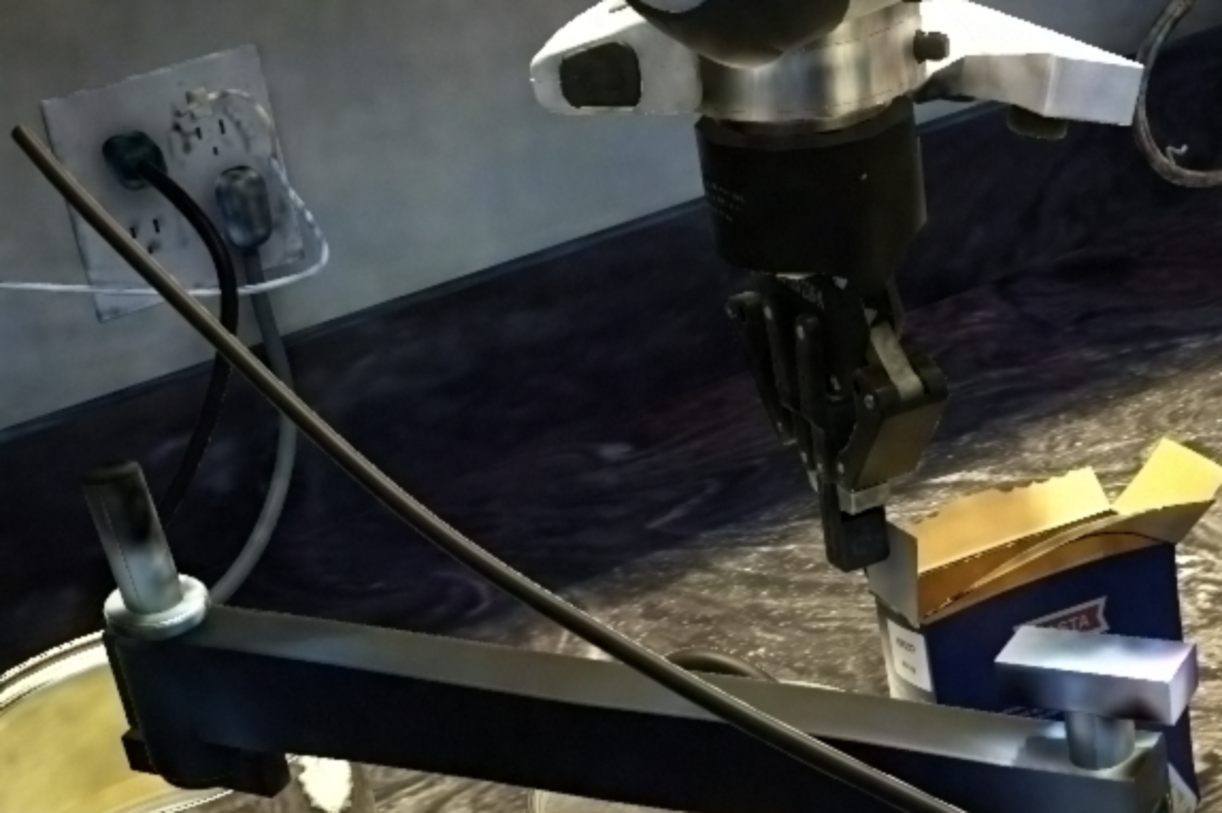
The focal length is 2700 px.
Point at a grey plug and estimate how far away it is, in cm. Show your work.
Position in the image: (256, 218)
Edge pixels: (236, 166), (251, 248)
Span in pixels = sqrt((251 - 236)**2 + (248 - 166)**2) = 83 px
Actual span ~ 4.2 cm
Depth = focal length * actual span / span in pixels = 2700 * 4.2 / 83 = 136.6 cm
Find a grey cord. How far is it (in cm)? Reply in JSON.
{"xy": [286, 430], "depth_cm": 141.6}
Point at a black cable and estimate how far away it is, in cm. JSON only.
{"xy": [224, 271], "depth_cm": 129.6}
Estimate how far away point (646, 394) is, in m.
1.558
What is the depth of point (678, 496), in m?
1.449
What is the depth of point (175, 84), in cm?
135.7
